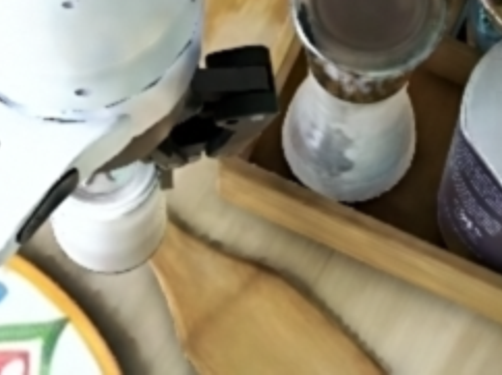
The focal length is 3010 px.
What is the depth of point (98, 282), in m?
1.390
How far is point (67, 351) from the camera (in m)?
1.362
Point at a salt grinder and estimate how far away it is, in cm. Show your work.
Pixel: (355, 141)
Endpoints: (282, 129), (414, 146)
Apparent span = √((414 − 282)² + (146 − 129)²) = 133 px
Actual span ≈ 6.1 cm
Depth = focal length × actual span / apparent span = 3010 × 6.1 / 133 = 138.1 cm
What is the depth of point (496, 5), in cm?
134.0
